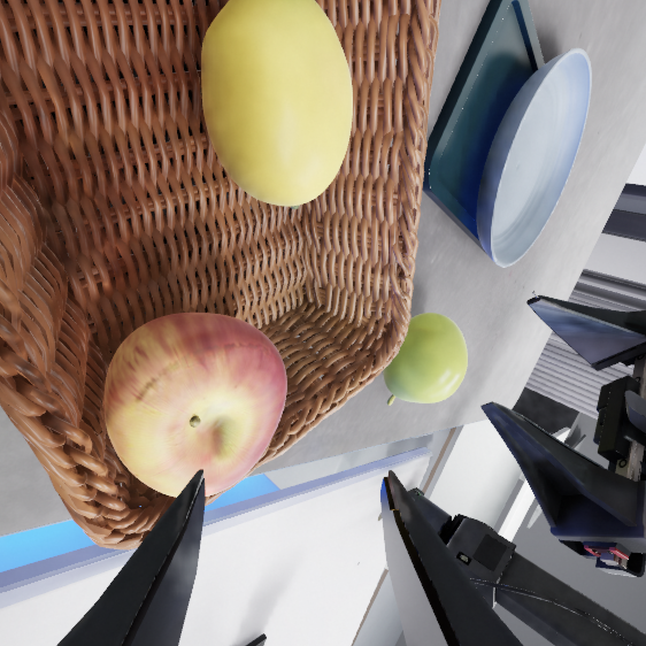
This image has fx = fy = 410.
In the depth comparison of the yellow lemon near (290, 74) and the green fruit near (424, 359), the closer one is the yellow lemon.
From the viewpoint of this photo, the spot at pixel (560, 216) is 64.9 cm away.
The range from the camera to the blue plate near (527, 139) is 41.0 cm.
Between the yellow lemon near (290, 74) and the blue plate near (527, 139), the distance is 36.6 cm.
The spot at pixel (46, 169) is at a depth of 13.4 cm.
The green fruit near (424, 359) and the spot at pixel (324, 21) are 26.1 cm apart.
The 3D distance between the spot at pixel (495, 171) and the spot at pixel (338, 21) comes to 21.5 cm.
